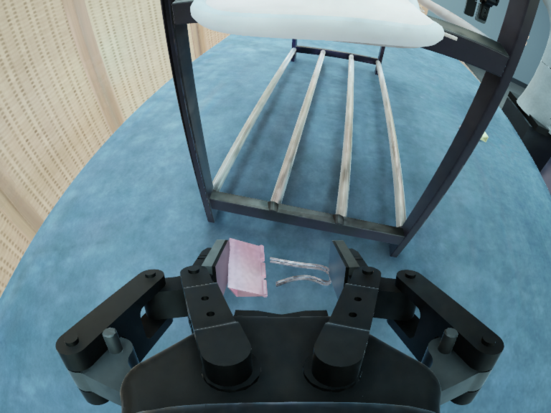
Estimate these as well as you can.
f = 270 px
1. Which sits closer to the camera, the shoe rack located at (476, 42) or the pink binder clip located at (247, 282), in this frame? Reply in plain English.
Of the shoe rack located at (476, 42) and the pink binder clip located at (247, 282), the lower depth value goes to the shoe rack.
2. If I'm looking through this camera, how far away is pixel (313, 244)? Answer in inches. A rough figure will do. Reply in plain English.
The z-distance from the camera to pixel (313, 244) is 10 in.
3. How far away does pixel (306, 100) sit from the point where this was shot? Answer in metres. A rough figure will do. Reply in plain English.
Pixel (306, 100) sits 0.34 m from the camera.
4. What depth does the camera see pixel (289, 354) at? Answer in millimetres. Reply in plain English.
Pixel (289, 354) is at a depth of 65 mm.
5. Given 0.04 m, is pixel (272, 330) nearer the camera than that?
No.
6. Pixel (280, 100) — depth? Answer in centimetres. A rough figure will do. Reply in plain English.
Looking through the camera, pixel (280, 100) is about 40 cm away.
